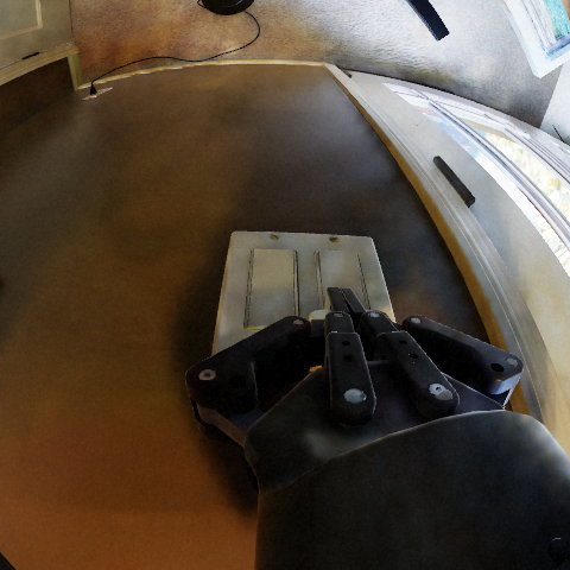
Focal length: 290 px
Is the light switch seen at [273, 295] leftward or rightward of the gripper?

left

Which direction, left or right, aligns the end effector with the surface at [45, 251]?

left

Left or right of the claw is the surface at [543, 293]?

right

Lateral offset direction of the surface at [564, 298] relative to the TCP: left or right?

right

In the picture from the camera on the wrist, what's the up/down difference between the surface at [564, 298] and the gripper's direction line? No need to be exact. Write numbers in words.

two centimetres down

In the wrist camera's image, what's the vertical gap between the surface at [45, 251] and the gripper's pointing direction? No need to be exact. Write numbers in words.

three centimetres up

